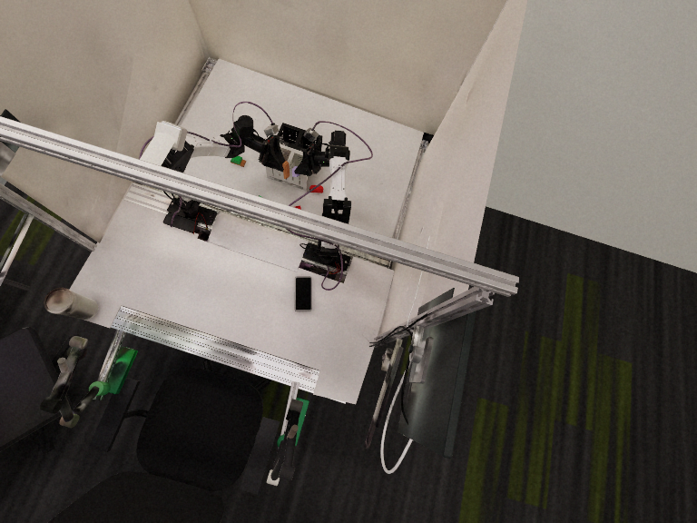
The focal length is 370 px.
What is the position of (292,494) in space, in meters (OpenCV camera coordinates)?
(-0.303, 1.262, 2.022)

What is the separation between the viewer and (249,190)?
1692 mm

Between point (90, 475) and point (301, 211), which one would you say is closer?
point (301, 211)

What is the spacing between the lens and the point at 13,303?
2125 mm

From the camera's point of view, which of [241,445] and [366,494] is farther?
[366,494]

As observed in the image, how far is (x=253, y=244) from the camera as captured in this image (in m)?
1.615

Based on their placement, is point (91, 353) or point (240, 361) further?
point (91, 353)

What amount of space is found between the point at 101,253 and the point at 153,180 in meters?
1.167

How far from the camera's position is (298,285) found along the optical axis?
157.8cm

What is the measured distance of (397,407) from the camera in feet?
7.288

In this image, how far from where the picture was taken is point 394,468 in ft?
2.921

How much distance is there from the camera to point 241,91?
1841 mm

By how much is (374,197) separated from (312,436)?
1.382m

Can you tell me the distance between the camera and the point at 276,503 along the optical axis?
200.0 centimetres

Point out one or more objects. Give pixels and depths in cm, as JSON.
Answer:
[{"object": "grey-beige cylinder", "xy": [60, 296], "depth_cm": 128.7}, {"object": "black phone", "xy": [301, 296], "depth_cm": 156.6}]

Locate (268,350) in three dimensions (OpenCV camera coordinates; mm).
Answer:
(-322, 355, 1496)

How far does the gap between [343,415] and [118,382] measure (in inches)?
47.74

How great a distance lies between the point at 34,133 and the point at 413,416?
3.002 ft
